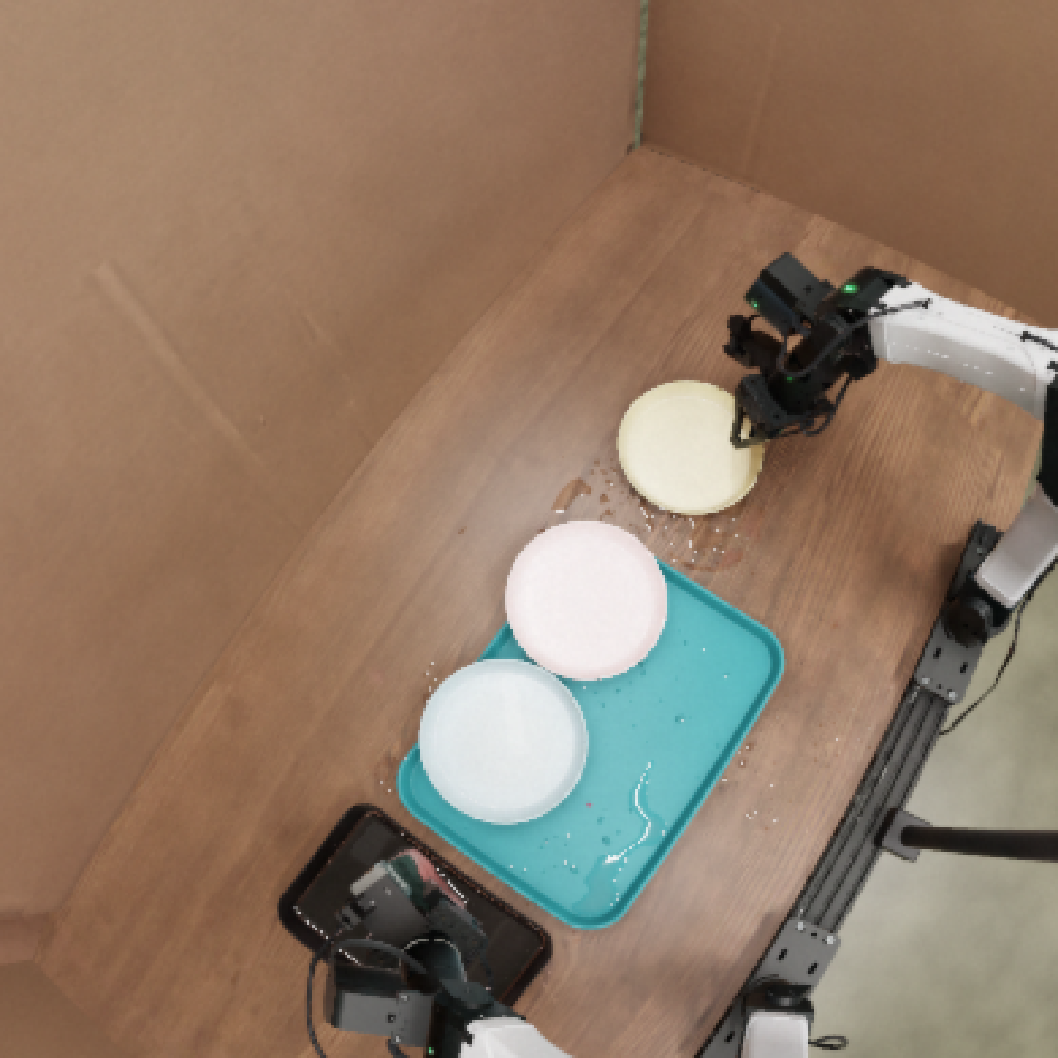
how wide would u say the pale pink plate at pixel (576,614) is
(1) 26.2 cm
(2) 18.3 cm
(2) 18.3 cm
